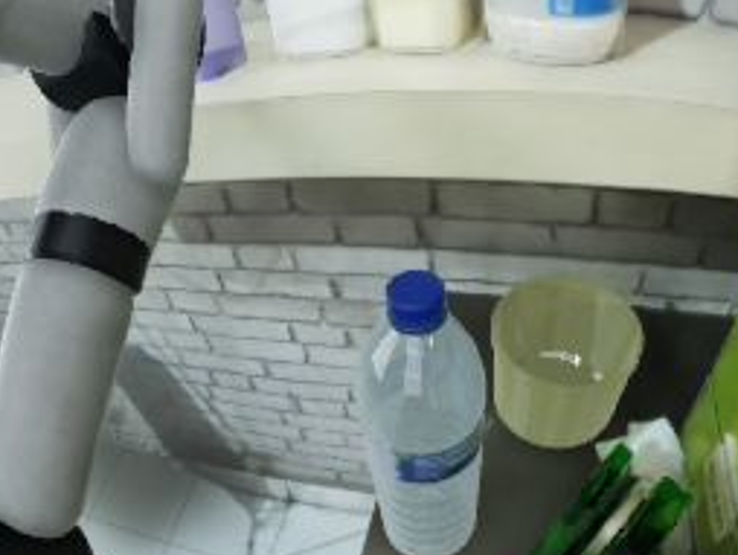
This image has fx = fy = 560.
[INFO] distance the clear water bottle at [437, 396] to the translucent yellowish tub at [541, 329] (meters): 0.345
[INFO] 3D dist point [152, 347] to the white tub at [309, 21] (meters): 0.878
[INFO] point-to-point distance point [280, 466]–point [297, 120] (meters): 1.132
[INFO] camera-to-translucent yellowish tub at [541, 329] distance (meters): 0.619
